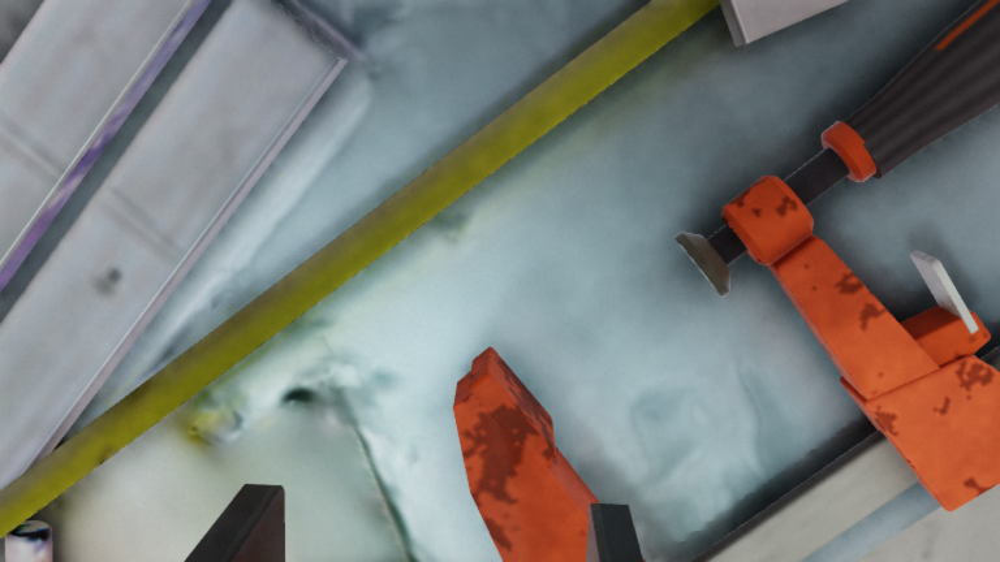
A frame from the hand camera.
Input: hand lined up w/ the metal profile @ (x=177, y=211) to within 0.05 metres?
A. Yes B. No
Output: B
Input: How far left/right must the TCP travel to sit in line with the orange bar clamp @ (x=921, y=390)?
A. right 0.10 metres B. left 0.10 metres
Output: A
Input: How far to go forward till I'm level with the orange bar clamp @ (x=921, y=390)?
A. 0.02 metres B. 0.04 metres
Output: B
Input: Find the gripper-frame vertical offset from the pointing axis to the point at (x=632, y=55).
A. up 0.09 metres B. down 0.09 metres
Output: A
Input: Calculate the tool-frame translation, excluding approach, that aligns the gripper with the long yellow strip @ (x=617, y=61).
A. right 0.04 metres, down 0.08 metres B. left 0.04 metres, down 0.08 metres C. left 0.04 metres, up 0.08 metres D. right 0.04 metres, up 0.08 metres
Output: D
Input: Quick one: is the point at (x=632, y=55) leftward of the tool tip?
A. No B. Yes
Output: A
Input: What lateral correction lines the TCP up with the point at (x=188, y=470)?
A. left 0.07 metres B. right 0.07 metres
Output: A
